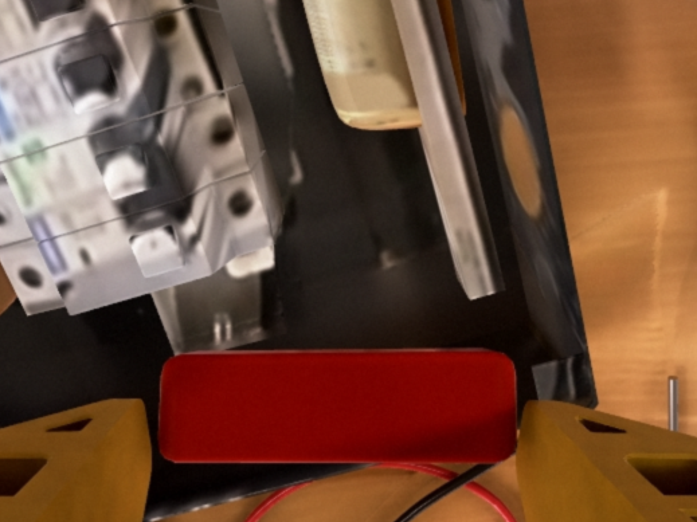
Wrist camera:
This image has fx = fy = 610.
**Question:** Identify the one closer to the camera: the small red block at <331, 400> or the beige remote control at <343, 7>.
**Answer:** the small red block

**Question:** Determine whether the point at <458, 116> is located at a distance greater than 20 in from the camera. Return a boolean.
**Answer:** false

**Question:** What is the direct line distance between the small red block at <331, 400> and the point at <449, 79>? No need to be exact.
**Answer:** 5 in

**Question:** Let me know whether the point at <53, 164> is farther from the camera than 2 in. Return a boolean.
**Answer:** true

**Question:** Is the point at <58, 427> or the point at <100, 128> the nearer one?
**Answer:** the point at <58, 427>

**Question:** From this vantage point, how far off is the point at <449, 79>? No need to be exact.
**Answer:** 7 in

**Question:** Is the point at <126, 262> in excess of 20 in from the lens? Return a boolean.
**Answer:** false

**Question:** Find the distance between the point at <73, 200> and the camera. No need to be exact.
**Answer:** 6 in

